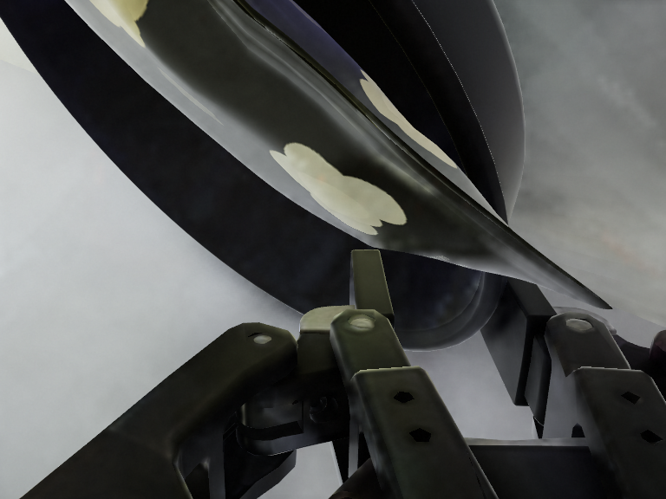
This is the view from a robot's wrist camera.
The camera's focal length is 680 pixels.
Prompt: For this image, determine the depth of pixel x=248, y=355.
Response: ~0.116 m

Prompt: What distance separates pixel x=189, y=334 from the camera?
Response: ~0.259 m

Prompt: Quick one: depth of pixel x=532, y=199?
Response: ~0.204 m

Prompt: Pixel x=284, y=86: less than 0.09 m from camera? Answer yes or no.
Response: yes

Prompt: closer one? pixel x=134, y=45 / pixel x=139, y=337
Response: pixel x=134, y=45

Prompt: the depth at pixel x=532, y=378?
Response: ~0.137 m

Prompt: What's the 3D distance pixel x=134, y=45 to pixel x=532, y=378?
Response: ~0.098 m

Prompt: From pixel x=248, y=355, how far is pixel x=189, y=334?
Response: ~0.150 m

